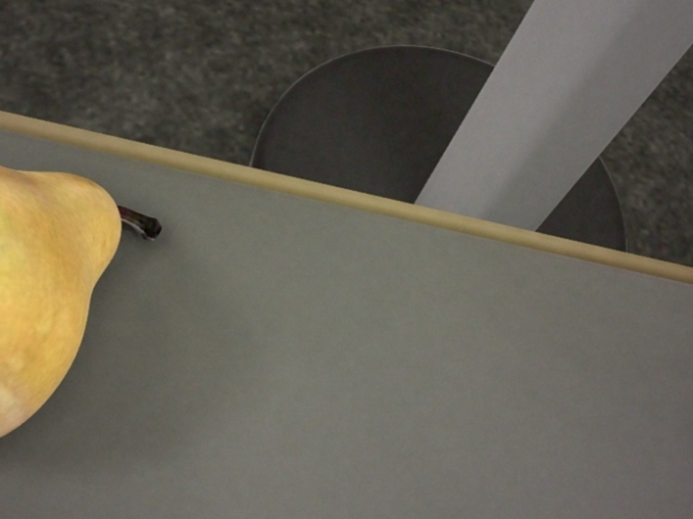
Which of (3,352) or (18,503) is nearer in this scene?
(3,352)

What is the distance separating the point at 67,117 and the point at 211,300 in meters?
1.025

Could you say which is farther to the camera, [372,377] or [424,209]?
[424,209]

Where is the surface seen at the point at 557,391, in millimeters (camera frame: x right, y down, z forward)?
(64, 40, 282)

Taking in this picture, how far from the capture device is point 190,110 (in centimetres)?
127.4

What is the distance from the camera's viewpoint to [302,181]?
0.980ft

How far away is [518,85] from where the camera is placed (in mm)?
790

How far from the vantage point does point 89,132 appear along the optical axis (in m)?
0.287

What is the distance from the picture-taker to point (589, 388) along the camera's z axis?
28.6 centimetres

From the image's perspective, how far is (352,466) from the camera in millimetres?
254

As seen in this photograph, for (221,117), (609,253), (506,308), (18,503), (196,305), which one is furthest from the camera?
(221,117)

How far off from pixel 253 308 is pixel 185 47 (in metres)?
1.123

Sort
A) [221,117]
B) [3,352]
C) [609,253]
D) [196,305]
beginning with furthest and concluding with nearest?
[221,117]
[609,253]
[196,305]
[3,352]

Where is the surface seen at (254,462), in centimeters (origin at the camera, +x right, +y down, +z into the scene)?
(-2.5, 5.5, 24.7)

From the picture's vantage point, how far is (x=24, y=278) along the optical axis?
0.188 meters

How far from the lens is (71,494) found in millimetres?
231

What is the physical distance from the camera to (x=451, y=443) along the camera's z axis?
0.265 m

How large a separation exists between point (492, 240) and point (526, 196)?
592mm

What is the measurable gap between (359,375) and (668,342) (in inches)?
4.18

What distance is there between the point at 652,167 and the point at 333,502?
130.4 cm

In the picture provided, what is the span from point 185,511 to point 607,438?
0.416 feet

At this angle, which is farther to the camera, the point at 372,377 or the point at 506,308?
the point at 506,308

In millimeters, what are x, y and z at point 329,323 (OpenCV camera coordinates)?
(-5, 19, 274)
